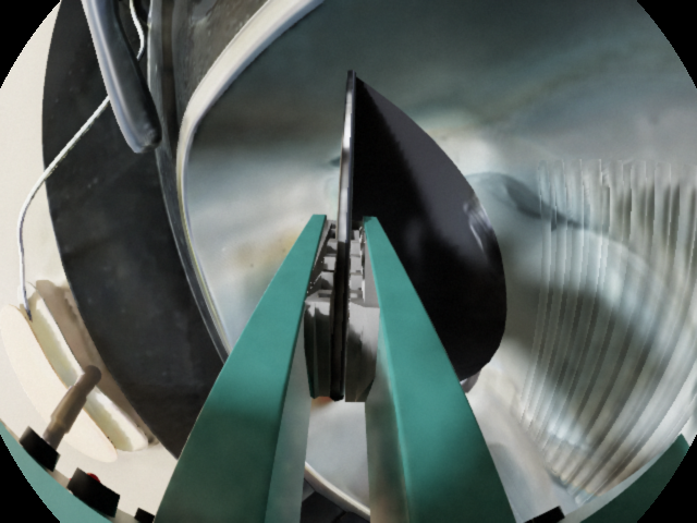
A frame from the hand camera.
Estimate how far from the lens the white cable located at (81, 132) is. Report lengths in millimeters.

About 128mm

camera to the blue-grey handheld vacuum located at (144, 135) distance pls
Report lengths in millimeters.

About 148mm

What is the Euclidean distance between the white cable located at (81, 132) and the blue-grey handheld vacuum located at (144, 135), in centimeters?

About 7.8cm

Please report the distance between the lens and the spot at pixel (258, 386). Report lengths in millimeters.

About 23mm

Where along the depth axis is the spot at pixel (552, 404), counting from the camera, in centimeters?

About 16.1cm

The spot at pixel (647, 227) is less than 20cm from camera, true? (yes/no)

Yes

